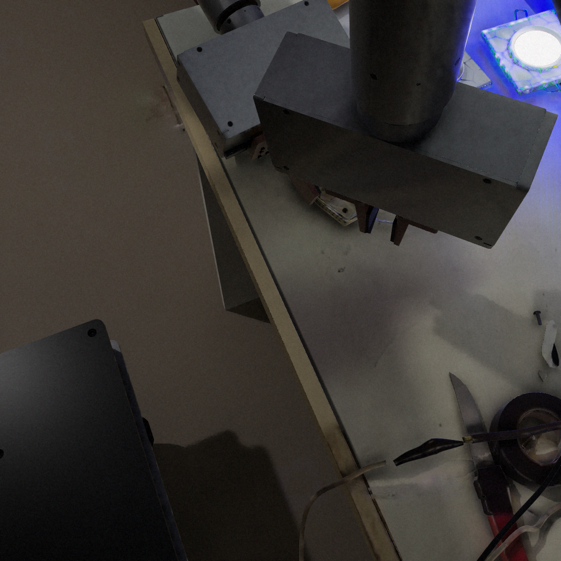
<question>What's the depth of the surface at (271, 517) in this frame? Give it in mm. Don't use digits.</question>
<answer>One thousand one hundred eighteen millimetres.</answer>
<question>If you measured from the camera, would the surface at (372, 170) or the white tape scrap at (549, 356) be closer?</question>
<answer>The surface at (372, 170).</answer>
<question>Identify whichever of the lit square spotlight at (537, 59) and the surface at (59, 407) lies farther from the camera.</question>
<answer>The surface at (59, 407).</answer>
<question>Find the depth of the surface at (193, 69). Give it in mm. Don't use digits.</question>
<answer>Four hundred ninety-seven millimetres.</answer>
<question>Has the surface at (194, 193) got more than 2900 millimetres of space between it and the camera?</question>
<answer>No.</answer>
<question>Find the real distance, not the image one, between the white tape scrap at (549, 356) and the lit square spotlight at (537, 59). Give it in mm. Don't use digits.</question>
<answer>Three hundred five millimetres.</answer>
